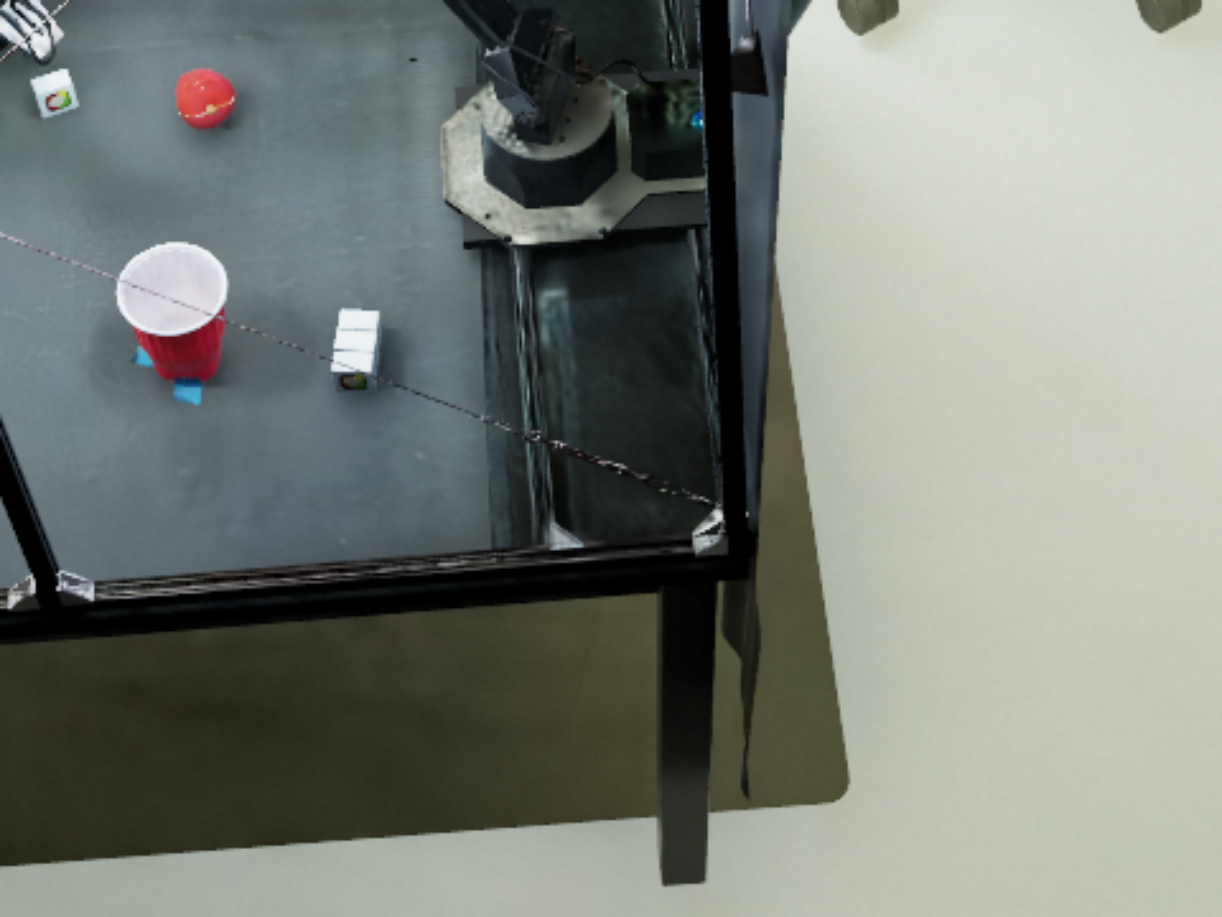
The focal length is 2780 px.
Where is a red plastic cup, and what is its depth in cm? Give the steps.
Location: (166, 329)
Edges: (171, 244), (171, 381)
Size in pixels = 381 - 244 = 137 px
Actual size ≈ 12.8 cm
Distance from the camera = focal length * actual size / size in pixels = 2780 * 12.8 / 137 = 259.7 cm
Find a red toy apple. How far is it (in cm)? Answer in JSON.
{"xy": [194, 82], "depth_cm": 268.3}
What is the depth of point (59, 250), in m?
2.66
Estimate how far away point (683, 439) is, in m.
2.50
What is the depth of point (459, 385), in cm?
255.0
